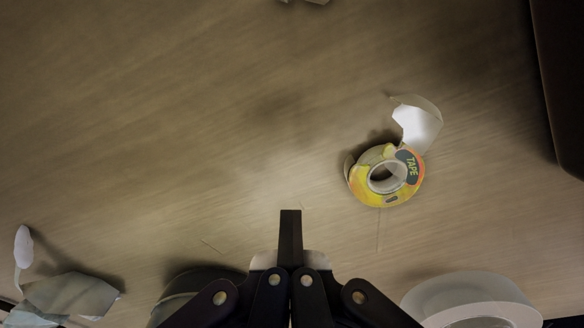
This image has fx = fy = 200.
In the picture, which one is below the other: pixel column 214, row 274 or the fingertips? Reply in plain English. Pixel column 214, row 274 appears below the fingertips in the picture.
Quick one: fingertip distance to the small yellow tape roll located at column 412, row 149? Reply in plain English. Roughly 93 millimetres.
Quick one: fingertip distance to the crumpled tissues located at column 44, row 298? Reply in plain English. Roughly 282 millimetres.
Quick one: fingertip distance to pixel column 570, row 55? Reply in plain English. Roughly 162 millimetres.
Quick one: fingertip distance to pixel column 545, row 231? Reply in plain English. Roughly 244 millimetres.
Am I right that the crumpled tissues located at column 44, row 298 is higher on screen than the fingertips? No.
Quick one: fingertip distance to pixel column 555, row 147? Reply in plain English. Roughly 186 millimetres.
